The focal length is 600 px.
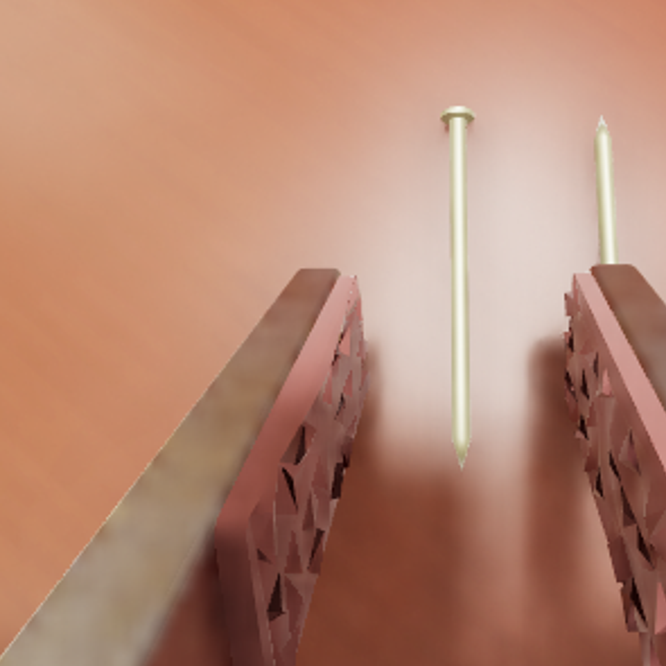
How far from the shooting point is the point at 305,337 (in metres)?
0.06

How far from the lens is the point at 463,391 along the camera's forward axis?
0.10 meters

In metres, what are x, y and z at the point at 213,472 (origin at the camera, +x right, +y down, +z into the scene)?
(-0.007, 0.008, 0.043)

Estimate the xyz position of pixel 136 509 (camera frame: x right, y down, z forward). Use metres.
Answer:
(-0.011, 0.010, 0.041)

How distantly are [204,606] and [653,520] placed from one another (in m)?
0.03

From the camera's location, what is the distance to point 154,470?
0.04m

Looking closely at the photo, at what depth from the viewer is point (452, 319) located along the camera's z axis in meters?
0.10

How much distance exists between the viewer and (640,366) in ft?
0.16

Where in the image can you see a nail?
(461,423)

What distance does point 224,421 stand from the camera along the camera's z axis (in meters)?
0.05

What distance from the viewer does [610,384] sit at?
0.164 ft

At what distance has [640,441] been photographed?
0.137 ft
